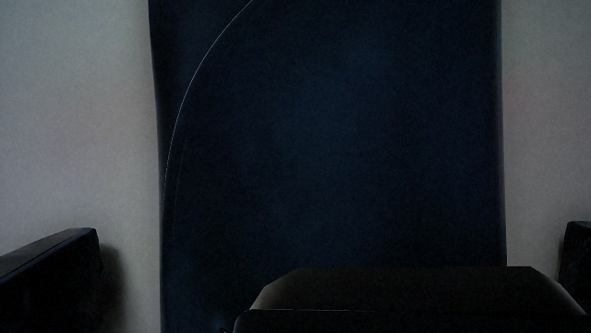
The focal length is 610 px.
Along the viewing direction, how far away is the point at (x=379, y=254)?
100 mm

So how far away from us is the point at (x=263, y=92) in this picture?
106 mm

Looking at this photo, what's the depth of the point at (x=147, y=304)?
139 mm

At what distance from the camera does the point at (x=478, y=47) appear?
102 mm

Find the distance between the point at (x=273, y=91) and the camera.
105 mm

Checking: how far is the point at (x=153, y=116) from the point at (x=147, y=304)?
43 mm

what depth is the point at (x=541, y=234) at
138 mm

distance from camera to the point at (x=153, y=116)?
139 mm

